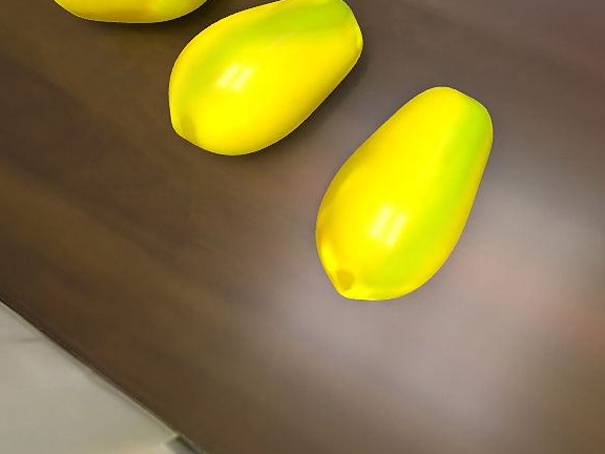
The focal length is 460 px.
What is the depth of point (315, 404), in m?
0.28
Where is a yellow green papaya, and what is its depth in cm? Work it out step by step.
Position in the image: (250, 65)
Endpoints: (171, 119), (358, 26)
Size in the image = √((358 − 171)² + (119 − 26)²) = 209 px
True size ≈ 10.7 cm
Distance from the camera = focal length × true size ÷ size in the image = 460 × 10.7 ÷ 209 = 23.6 cm
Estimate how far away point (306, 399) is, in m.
0.28
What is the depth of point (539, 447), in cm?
24.7
